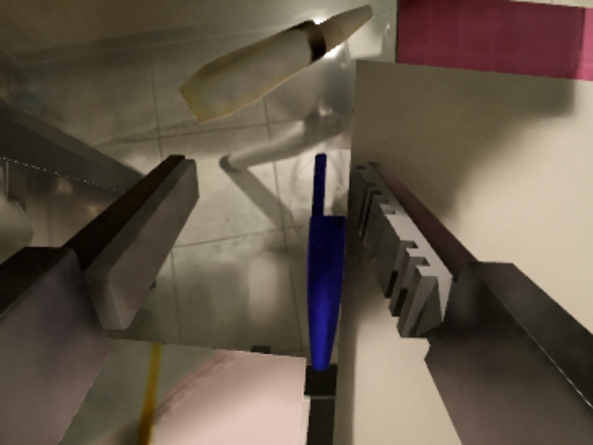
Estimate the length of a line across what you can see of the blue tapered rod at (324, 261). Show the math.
Real size ≈ 1.0 cm
Opposite edges: (307, 261), (344, 261)
Size in pixels = 344 - 307 = 37 px
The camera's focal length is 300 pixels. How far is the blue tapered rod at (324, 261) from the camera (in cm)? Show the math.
Depth = focal length * real size / size in pixels = 300 * 1.0 / 37 = 8.1 cm
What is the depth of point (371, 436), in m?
0.08
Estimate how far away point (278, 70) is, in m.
0.09
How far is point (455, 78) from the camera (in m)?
0.09
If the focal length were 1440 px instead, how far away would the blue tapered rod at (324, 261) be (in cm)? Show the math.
Depth = focal length * real size / size in pixels = 1440 * 1.0 / 37 = 38.9 cm
